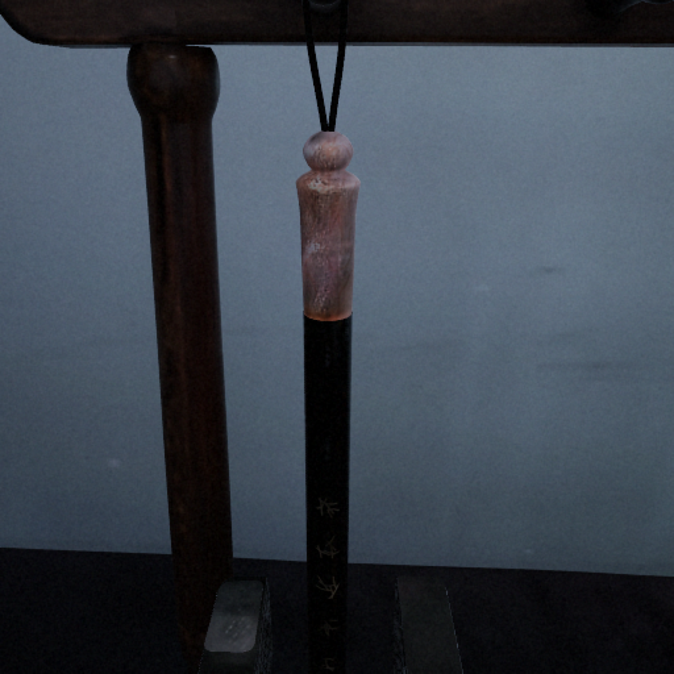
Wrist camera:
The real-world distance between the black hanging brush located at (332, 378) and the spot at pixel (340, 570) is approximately 4.2 cm.
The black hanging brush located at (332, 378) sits 10.0 cm from the camera.
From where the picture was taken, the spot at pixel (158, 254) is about 10.5 cm away.
